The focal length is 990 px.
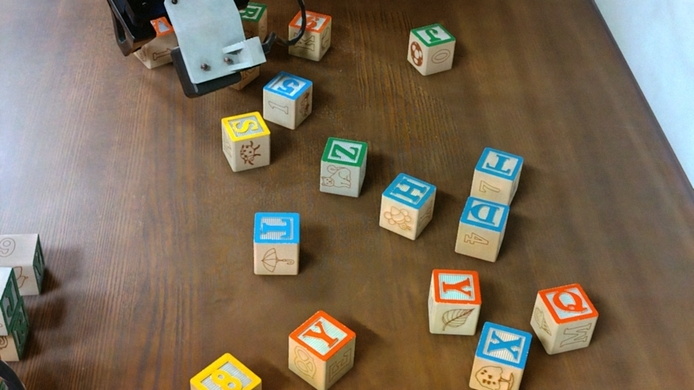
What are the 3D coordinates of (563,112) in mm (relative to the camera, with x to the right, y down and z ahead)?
(183, -69, 835)

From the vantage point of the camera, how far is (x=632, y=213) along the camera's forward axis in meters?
0.74

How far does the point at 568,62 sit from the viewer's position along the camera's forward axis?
895 millimetres

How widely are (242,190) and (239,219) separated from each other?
1.23 inches

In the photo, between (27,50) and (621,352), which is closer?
(621,352)

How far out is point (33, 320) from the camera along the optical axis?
0.63 m

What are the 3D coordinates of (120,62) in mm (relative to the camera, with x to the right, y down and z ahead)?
(-197, -115, 860)

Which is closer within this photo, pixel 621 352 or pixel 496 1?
pixel 621 352

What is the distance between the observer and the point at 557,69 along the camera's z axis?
88.5cm

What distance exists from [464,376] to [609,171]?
0.811ft

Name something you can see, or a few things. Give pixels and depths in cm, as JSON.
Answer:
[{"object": "wooden block", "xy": [435, 57], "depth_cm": 85.8}]

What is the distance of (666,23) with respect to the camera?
2.669ft

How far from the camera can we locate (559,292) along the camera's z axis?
0.63 metres

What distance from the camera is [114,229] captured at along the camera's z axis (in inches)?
27.62

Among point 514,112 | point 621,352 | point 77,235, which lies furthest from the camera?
point 514,112

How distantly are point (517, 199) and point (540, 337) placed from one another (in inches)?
5.51

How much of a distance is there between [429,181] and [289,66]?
18.9 centimetres

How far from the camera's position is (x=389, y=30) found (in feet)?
3.02
